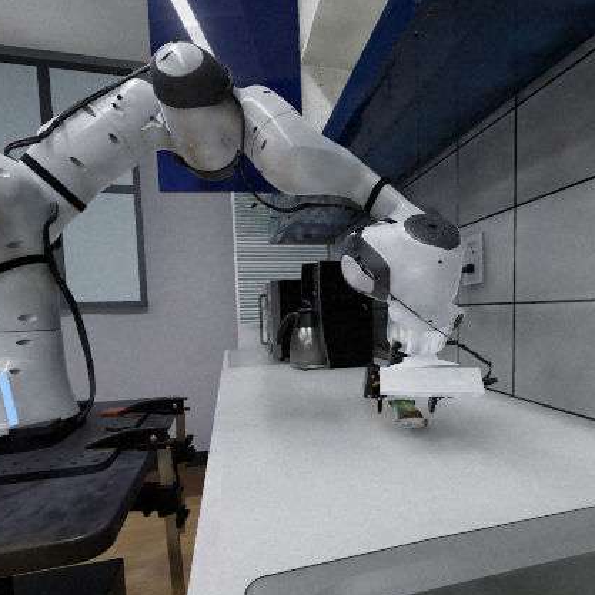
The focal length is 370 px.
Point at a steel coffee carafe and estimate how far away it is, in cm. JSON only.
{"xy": [308, 353], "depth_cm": 126.4}
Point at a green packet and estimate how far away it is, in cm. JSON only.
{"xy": [407, 407], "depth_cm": 66.1}
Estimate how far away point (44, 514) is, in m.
0.379
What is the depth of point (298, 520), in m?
0.357
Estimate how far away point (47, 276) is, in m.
0.570
